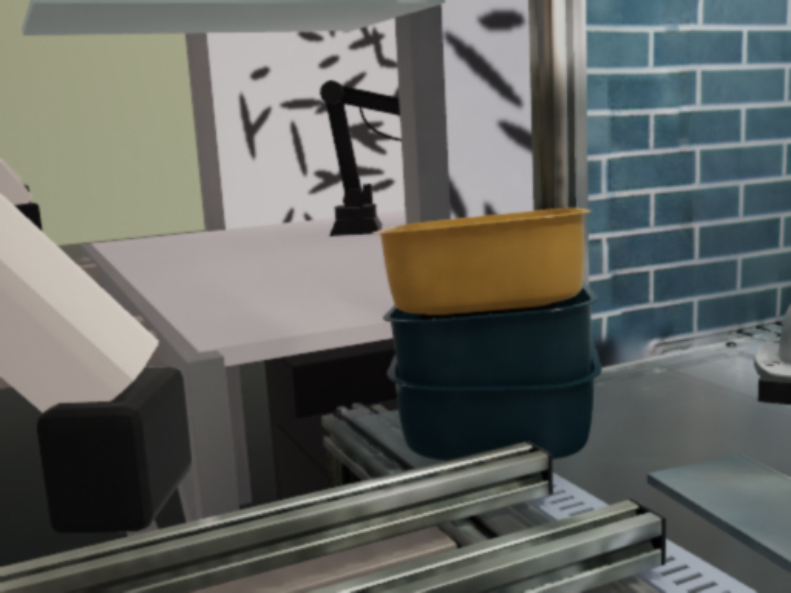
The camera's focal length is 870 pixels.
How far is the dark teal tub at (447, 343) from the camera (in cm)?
64.5
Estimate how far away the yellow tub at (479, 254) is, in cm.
63.7
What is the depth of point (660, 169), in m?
0.91
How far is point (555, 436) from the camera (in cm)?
63.4
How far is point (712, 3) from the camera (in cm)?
89.8
